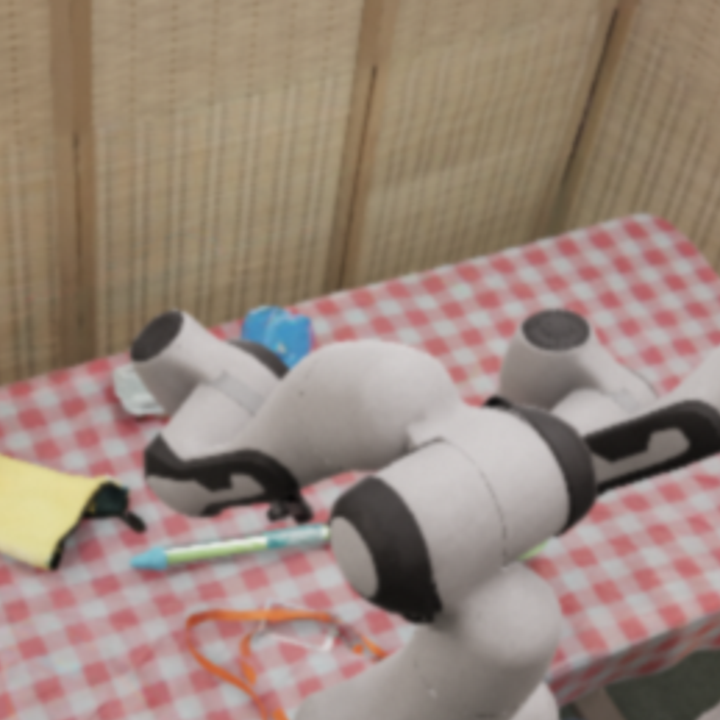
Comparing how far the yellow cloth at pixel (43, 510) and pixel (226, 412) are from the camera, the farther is the yellow cloth at pixel (43, 510).
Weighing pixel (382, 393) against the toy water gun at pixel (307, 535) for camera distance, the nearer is pixel (382, 393).
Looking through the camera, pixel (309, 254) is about 2.66m away.
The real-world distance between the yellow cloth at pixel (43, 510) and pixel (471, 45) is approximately 1.09m.
